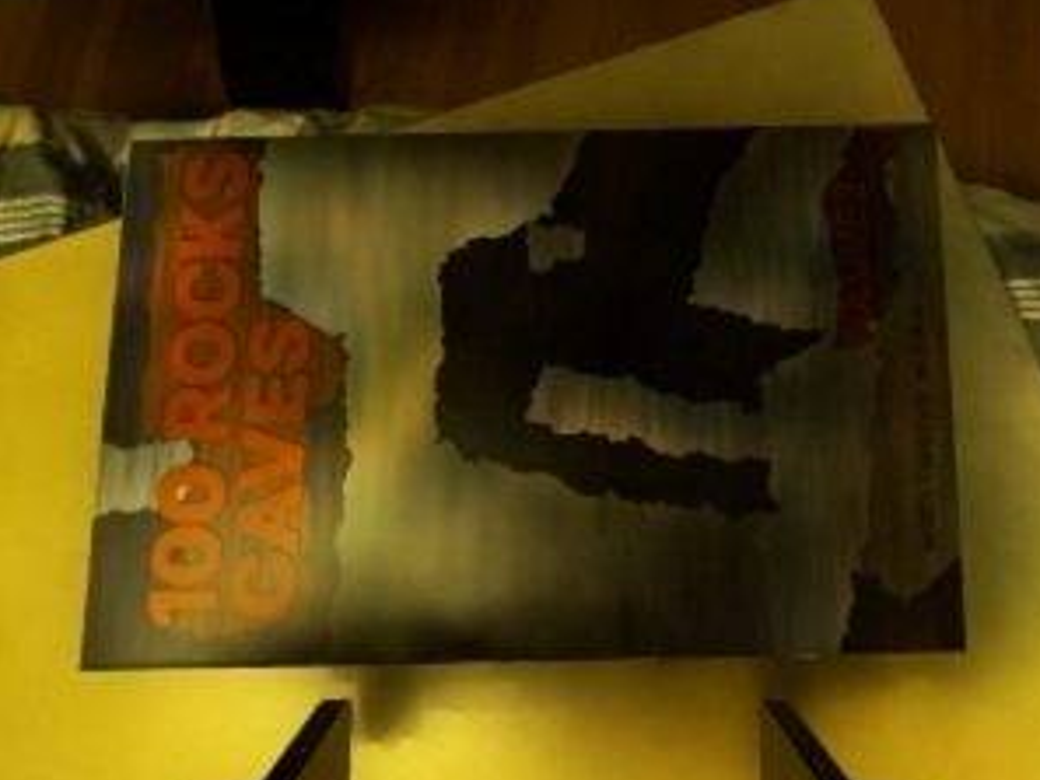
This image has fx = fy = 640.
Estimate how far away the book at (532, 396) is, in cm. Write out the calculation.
True size ~ 16.9 cm
Edges: (105, 405), (952, 388)
Apparent size = sqrt((952 - 105)**2 + (405 - 388)**2) = 847 px
Distance from the camera = focal length * true size / apparent size = 640 * 16.9 / 847 = 12.8 cm
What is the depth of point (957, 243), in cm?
16.1
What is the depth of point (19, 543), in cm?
15.4
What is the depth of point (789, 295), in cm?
13.0
